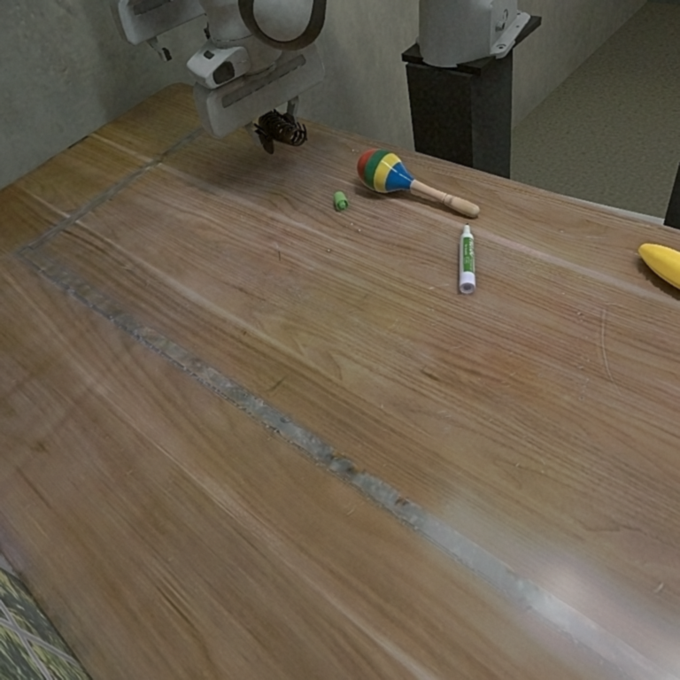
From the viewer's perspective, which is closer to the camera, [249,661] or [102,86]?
[249,661]

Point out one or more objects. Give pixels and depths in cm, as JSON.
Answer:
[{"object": "yellow banana", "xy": [663, 262], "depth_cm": 63.8}, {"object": "colourful maraca", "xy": [391, 177], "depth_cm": 82.1}]

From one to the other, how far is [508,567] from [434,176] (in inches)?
22.10

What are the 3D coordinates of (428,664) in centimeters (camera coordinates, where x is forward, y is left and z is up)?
(45.8, -6.7, -24.8)

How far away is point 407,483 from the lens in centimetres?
55.9

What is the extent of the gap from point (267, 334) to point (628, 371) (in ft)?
1.295

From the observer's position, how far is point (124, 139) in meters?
1.126

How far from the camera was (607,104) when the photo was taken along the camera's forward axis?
2.404m

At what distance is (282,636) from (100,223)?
2.332 feet

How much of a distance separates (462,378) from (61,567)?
17.09 inches

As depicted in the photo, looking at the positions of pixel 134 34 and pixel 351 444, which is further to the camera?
pixel 134 34

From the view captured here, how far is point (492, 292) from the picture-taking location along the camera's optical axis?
27.36 inches

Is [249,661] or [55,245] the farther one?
[55,245]

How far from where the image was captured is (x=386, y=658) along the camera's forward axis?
0.466 m

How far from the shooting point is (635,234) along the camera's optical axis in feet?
2.336

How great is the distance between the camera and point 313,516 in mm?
555

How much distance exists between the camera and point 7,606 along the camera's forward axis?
1.529 feet

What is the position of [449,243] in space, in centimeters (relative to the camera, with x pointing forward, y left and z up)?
(76.4, -13.9, 12.2)
